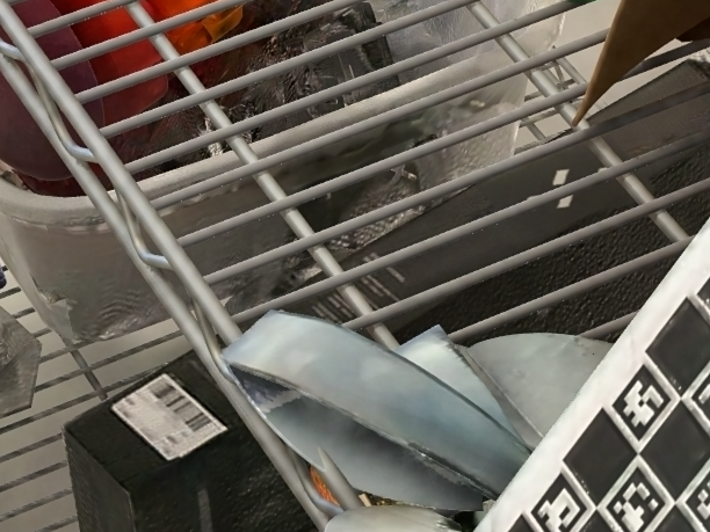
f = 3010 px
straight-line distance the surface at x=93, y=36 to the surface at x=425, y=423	79 cm
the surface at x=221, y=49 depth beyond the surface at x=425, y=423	16 cm
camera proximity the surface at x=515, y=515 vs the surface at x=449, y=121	the surface at x=515, y=515
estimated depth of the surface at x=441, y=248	163 cm
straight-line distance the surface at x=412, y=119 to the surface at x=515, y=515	89 cm
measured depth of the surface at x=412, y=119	172 cm
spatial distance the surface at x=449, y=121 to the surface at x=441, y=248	14 cm
